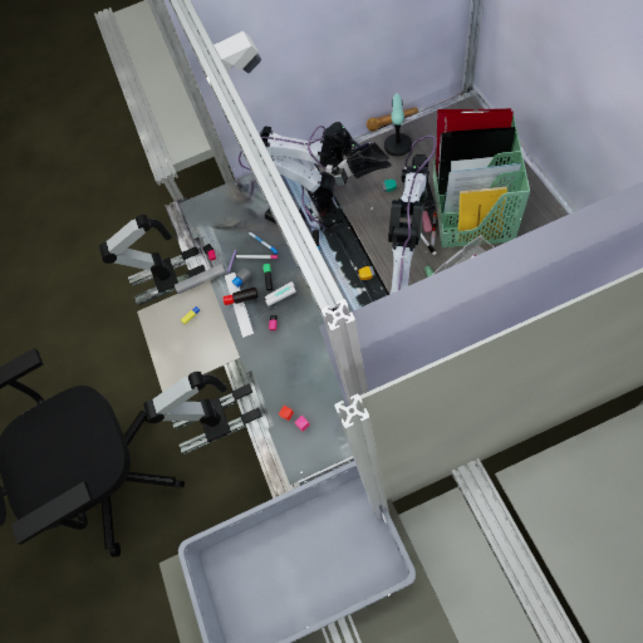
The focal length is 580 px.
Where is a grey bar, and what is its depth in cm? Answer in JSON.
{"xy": [187, 283], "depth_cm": 211.5}
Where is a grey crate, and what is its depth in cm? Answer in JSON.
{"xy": [276, 584], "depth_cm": 164.8}
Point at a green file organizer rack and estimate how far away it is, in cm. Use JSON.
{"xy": [520, 185], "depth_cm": 189.6}
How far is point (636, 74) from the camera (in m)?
1.54
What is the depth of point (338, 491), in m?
1.74
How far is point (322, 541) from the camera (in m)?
1.68
